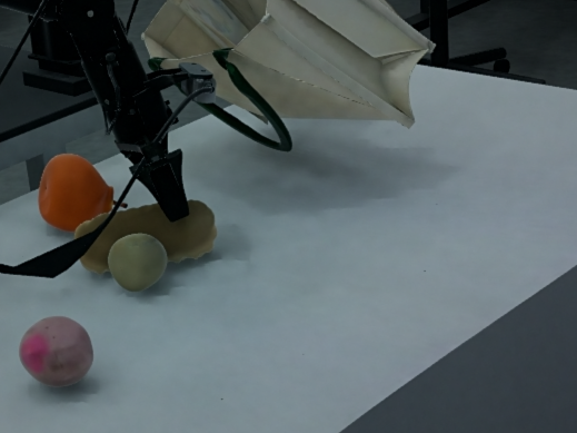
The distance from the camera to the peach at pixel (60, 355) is 1.2 metres.
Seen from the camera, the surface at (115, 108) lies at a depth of 1.4 metres.
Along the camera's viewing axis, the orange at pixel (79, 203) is 1.5 metres out.
